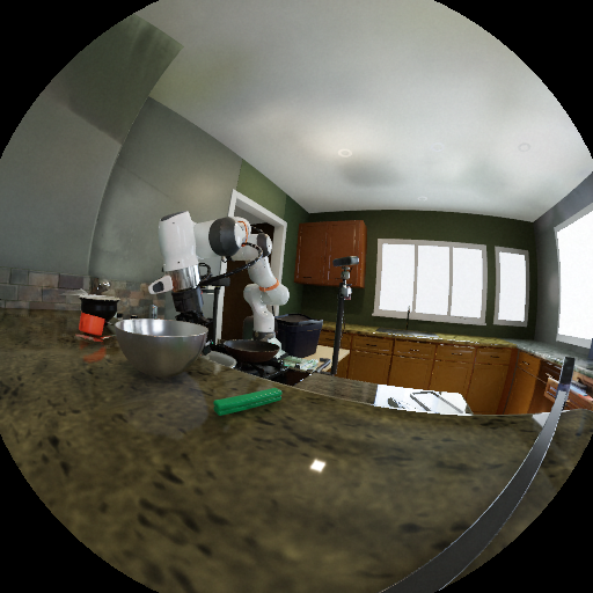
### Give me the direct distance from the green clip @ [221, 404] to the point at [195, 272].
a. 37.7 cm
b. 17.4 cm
a. 37.7 cm

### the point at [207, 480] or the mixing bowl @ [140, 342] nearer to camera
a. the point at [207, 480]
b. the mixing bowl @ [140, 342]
a. the point at [207, 480]

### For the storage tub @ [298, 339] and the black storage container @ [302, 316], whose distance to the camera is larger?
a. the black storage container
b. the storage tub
a. the black storage container

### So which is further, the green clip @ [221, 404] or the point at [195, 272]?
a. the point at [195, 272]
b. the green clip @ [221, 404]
a. the point at [195, 272]

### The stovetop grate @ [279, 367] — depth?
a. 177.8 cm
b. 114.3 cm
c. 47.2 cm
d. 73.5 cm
d. 73.5 cm

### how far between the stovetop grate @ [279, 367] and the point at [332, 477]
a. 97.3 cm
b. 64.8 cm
b. 64.8 cm

